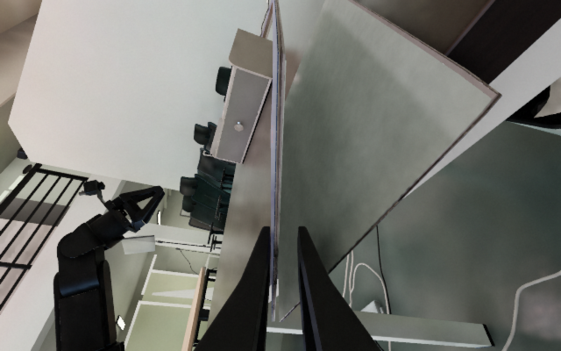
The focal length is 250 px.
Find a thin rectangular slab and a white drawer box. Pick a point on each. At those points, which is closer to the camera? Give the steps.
Thin rectangular slab: pixel (365, 112), depth ~ 11.0 cm
White drawer box: pixel (241, 105), depth ~ 48.3 cm
Depths: 11.0 < 48.3
Answer: thin rectangular slab
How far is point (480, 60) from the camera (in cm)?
7.9
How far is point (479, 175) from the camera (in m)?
0.809
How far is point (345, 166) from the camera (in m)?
0.115
